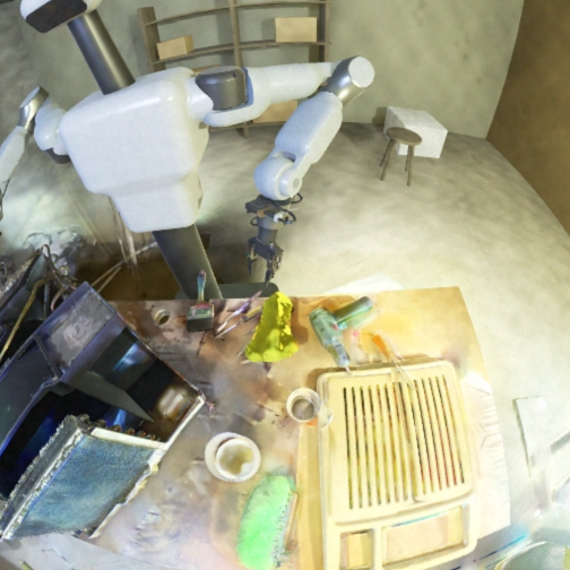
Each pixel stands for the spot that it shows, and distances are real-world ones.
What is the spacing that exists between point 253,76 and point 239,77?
0.034 metres

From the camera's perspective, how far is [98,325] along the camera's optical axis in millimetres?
390

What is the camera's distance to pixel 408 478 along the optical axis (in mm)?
492

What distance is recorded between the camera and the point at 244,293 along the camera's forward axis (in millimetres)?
1466

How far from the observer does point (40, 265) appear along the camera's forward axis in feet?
1.637

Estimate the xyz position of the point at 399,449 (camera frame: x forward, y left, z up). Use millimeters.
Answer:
(538, -261, -374)

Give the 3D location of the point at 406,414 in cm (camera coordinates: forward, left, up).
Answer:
(59.0, -29.0, -30.9)

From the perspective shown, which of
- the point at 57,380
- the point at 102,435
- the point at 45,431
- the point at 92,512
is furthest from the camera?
the point at 45,431

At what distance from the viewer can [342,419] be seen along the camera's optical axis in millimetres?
593

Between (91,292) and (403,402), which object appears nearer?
(91,292)

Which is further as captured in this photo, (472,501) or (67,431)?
(472,501)

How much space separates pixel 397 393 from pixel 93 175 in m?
0.868

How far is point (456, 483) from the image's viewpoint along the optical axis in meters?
0.477

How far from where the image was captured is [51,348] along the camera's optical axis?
0.364m

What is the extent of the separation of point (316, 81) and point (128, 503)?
107.8cm

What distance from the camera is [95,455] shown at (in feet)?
1.097

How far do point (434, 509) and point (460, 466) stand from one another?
0.126 m

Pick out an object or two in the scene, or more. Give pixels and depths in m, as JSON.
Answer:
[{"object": "yellow cloth", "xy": [270, 337], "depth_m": 0.685}, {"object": "paint brush", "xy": [198, 317], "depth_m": 0.766}, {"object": "green power drill", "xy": [328, 327], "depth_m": 0.695}]
